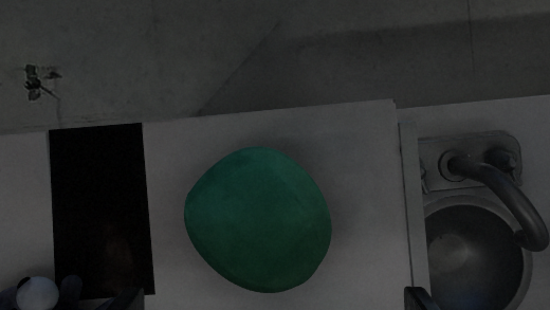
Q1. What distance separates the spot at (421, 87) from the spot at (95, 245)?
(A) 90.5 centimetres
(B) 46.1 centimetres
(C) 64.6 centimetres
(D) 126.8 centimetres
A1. A

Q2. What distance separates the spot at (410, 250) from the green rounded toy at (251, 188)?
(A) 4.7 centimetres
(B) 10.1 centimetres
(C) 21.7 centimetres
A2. B

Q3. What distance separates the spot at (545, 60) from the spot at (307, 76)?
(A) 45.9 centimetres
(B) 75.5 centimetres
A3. A

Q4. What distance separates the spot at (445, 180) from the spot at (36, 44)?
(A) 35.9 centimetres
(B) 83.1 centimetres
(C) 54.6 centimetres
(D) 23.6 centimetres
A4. B

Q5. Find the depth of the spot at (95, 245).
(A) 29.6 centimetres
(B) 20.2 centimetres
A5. A

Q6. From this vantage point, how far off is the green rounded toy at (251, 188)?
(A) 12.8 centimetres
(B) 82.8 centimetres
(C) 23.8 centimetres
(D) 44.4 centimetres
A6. C

